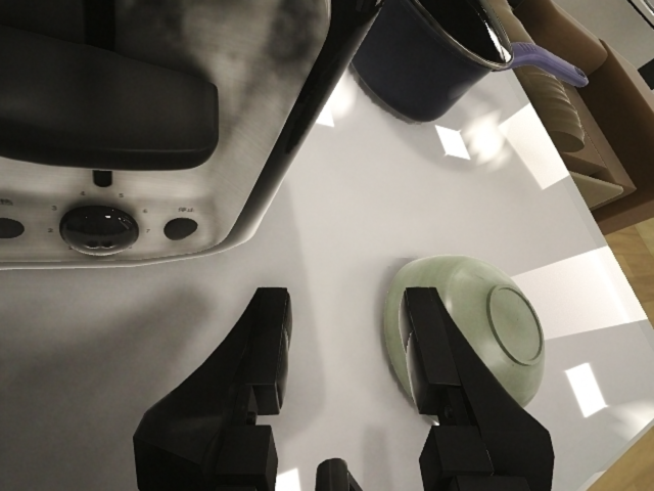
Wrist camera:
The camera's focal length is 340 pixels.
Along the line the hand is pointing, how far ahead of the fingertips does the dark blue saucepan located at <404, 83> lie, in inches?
About 10.2 inches, forward only.
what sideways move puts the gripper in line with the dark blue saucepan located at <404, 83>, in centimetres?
Should be 6.8 centimetres to the right.
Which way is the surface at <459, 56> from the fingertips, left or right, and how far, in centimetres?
Something like 11.0 centimetres to the right.
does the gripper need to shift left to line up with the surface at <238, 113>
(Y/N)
Y.
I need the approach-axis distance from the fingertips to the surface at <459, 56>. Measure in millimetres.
239 millimetres in the pointing direction.
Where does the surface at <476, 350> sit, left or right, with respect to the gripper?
It's right for the surface at <476, 350>.
